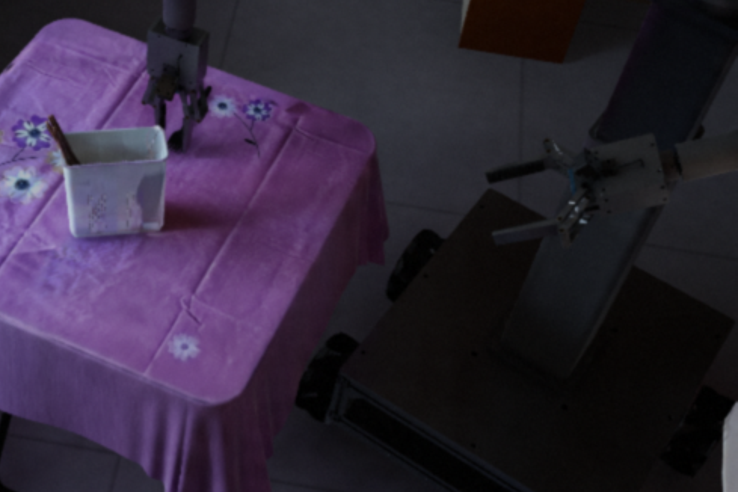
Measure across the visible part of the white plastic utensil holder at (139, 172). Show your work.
Real size ≈ 14.3 cm
Edges: (64, 185), (165, 178)
Size in the image = √((165 - 64)² + (185 - 178)²) = 101 px
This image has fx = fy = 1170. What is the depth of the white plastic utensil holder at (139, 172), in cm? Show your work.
Depth = focal length × real size / size in the image = 1170 × 14.3 / 101 = 165.7 cm
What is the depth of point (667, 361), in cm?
219.6
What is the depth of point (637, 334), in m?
2.229
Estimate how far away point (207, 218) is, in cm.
178.7
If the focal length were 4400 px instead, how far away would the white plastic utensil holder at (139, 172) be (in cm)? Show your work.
Depth = focal length × real size / size in the image = 4400 × 14.3 / 101 = 623.0 cm
